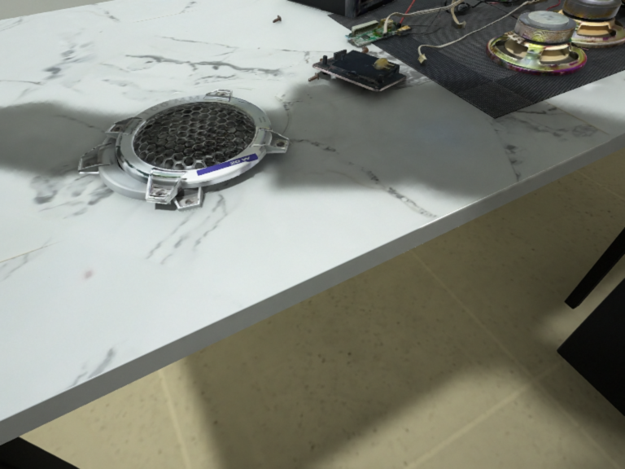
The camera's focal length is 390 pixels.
Depth ordering question: the green circuit board seen at x=373, y=31 in front of the round speaker driver seen at x=527, y=46 relative to the camera?
A: No
B: Yes
A
Find the difference in distance from the camera, the black rectangular panel seen at x=372, y=68 versus the silver grille seen at x=107, y=169.
A: 0.342 meters
B: 0.044 meters
C: 0.087 meters
D: 0.173 meters
C
How much more remote from the camera is the spot at pixel x=512, y=275 than the spot at pixel x=148, y=94?
A: 1.249 meters
B: 0.825 meters
B
Say the depth of the spot at pixel x=271, y=331.
A: 1.067 meters
B: 0.699 meters
A
Of the spot at pixel x=391, y=173 and the spot at pixel x=387, y=103, which sits deeper in the scene?
A: the spot at pixel x=391, y=173
B: the spot at pixel x=387, y=103
B
For this image, determine the depth of the spot at pixel x=230, y=123.
A: 0.450 meters
B: 0.674 meters
C: 0.301 meters
D: 0.201 meters
C
